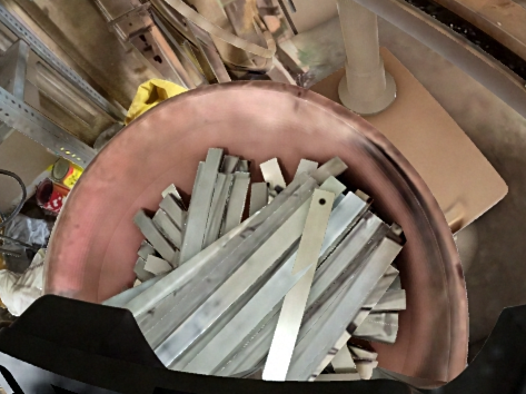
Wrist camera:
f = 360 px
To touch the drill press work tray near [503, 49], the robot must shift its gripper 188 mm right, 151 mm up and 226 mm forward.
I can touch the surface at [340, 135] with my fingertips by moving 23 mm right, 58 mm up and 235 mm forward.
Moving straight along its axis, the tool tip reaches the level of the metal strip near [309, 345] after 125 mm.
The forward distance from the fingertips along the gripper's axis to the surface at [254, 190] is 251 mm.
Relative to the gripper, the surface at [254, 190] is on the left.
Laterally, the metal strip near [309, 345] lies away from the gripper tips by 6 mm left.
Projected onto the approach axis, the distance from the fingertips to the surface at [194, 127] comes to 282 mm.
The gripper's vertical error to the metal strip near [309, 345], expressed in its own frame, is 106 mm down.
